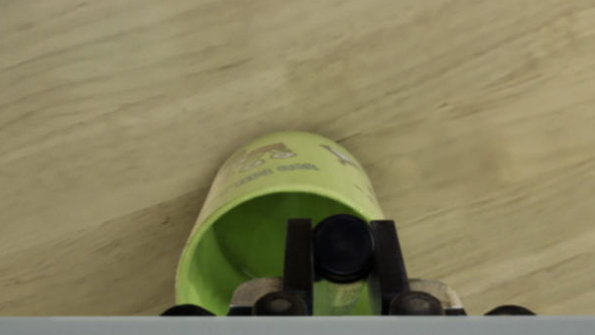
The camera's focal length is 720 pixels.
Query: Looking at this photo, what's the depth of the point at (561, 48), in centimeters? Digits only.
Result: 34.1
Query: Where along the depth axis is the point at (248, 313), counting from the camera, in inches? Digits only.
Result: 6.5
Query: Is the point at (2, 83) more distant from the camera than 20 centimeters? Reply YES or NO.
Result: YES.
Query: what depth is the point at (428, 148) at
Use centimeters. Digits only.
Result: 35.4
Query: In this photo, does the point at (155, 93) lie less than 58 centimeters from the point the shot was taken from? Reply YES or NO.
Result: YES.
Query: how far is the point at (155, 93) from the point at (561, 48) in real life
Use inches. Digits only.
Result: 7.7
